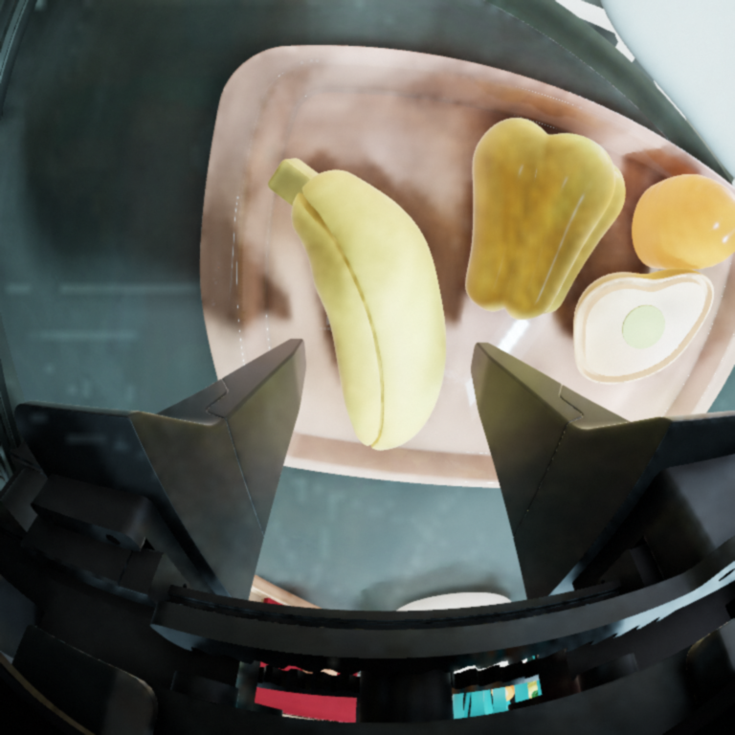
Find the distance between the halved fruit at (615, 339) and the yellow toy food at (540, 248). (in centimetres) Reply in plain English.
The direct distance between the halved fruit at (615, 339) and the yellow toy food at (540, 248) works out to 4.4 cm.
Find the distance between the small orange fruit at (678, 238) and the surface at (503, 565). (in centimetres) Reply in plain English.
The direct distance between the small orange fruit at (678, 238) and the surface at (503, 565) works out to 22.3 cm.
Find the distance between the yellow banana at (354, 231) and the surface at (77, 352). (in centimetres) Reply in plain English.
The direct distance between the yellow banana at (354, 231) and the surface at (77, 352) works out to 14.7 cm.
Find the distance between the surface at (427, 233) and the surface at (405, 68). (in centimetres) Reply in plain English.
The direct distance between the surface at (427, 233) and the surface at (405, 68) works out to 5.0 cm.
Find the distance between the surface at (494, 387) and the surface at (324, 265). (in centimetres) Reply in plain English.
The direct distance between the surface at (494, 387) and the surface at (324, 265) works out to 5.2 cm.
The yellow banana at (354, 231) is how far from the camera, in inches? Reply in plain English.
The yellow banana at (354, 231) lies at roughly 3.0 in from the camera.
